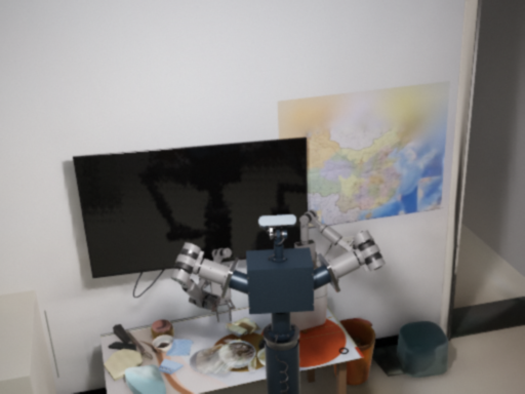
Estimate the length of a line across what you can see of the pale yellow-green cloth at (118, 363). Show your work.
Real span ~ 18.2 cm
Opposite edges: (107, 371), (137, 352)
Apparent span = sqrt((137 - 107)**2 + (371 - 352)**2) = 36 px
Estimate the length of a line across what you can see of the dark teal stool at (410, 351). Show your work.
Real span ~ 30.4 cm
Opposite edges: (410, 323), (410, 376)
Apparent span = 376 - 323 = 53 px
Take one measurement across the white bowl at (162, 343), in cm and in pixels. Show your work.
Real span ~ 10.1 cm
Opposite edges: (153, 343), (173, 343)
Apparent span = 173 - 153 = 20 px
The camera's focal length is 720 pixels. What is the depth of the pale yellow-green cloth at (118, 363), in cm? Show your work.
Distance = focal length * real span / apparent span = 720 * 18.2 / 36 = 364.0 cm
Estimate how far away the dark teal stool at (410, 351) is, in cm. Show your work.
Distance = focal length * real span / apparent span = 720 * 30.4 / 53 = 413.0 cm
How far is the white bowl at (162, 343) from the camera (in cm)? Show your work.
Distance = focal length * real span / apparent span = 720 * 10.1 / 20 = 363.6 cm
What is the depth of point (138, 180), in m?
3.418
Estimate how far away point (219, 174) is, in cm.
352.1
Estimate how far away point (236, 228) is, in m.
3.668
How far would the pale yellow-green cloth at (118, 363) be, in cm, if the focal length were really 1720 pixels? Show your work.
Distance = focal length * real span / apparent span = 1720 * 18.2 / 36 = 869.6 cm
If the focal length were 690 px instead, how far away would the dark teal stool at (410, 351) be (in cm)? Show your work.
Distance = focal length * real span / apparent span = 690 * 30.4 / 53 = 395.8 cm
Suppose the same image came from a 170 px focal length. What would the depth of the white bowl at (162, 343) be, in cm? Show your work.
Distance = focal length * real span / apparent span = 170 * 10.1 / 20 = 85.8 cm
